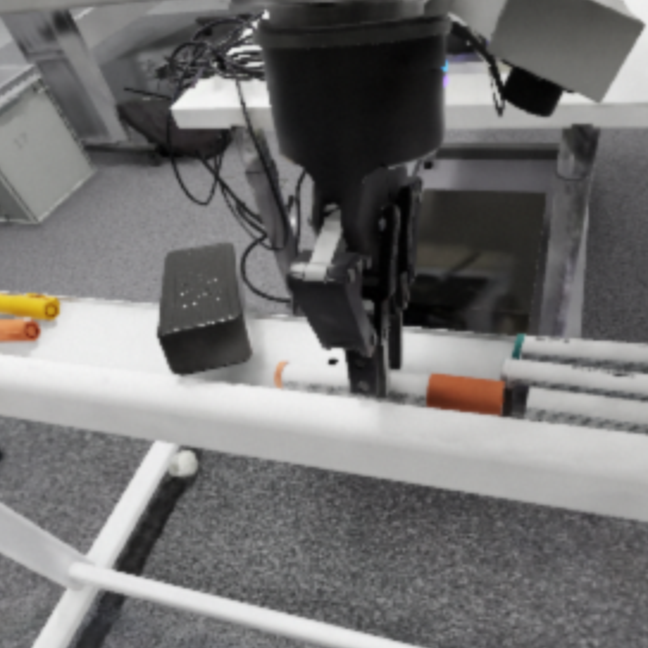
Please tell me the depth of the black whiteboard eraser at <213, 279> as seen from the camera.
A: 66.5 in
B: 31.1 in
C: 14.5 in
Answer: C
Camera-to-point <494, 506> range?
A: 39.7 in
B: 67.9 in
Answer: A
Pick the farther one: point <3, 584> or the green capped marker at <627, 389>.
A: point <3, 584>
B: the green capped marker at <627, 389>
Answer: A
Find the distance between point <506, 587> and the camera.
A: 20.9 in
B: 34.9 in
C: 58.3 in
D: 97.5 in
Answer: B
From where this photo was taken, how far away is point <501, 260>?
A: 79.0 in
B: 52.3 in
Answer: B
